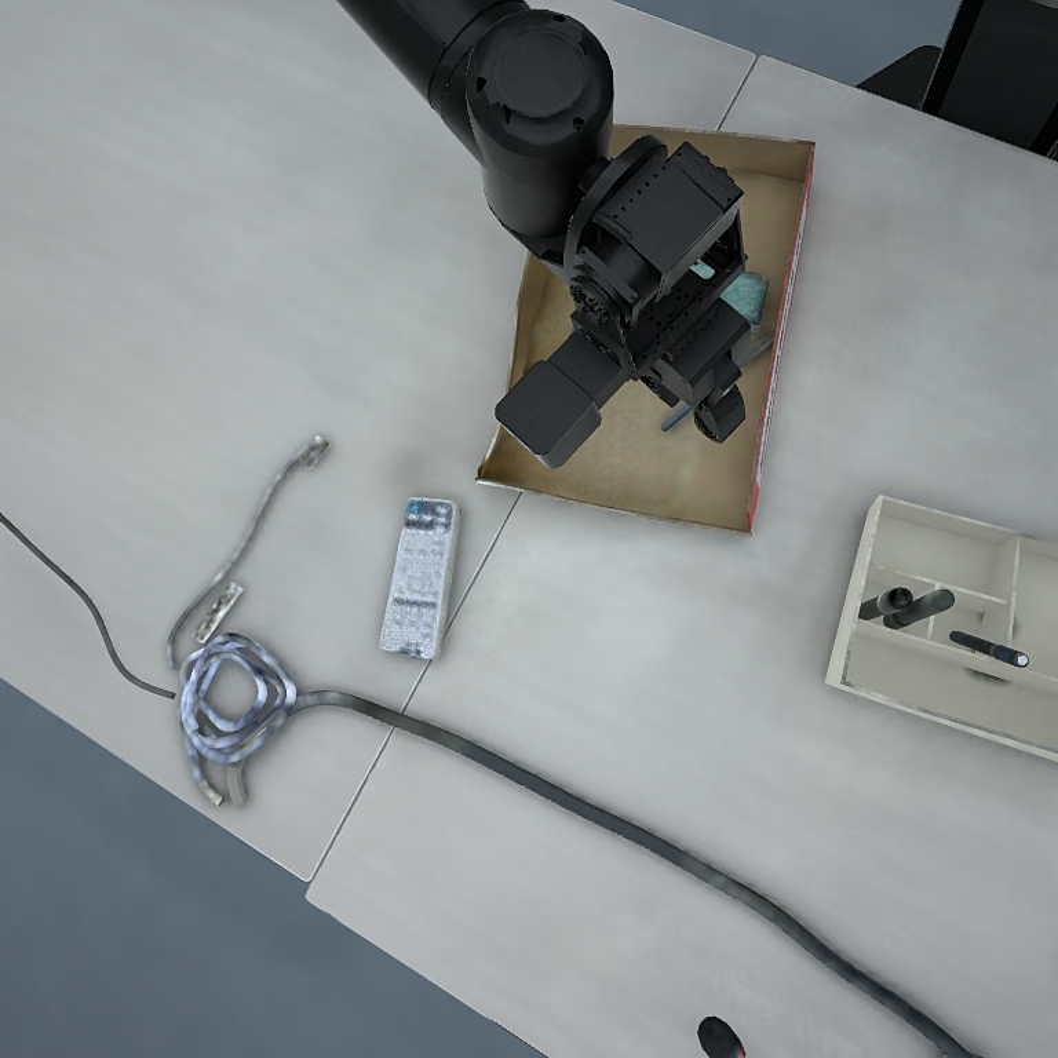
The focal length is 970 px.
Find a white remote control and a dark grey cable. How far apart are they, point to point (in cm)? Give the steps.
White remote control: at (436, 531), depth ≈ 85.8 cm
Dark grey cable: at (146, 688), depth ≈ 89.6 cm
Difference across the image ≈ 30.7 cm
Depth difference = 89.6 - 85.8 = 3.8 cm
Straight-line distance = √(difference across the image² + depth difference²) = √(30.7² + 3.8²) = 30.9 cm
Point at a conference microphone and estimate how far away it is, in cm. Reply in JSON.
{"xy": [715, 1044], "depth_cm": 68.1}
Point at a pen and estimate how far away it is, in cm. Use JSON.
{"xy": [959, 638], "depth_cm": 76.6}
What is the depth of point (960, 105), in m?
1.041
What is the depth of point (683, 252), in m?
0.500
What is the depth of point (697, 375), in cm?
60.0
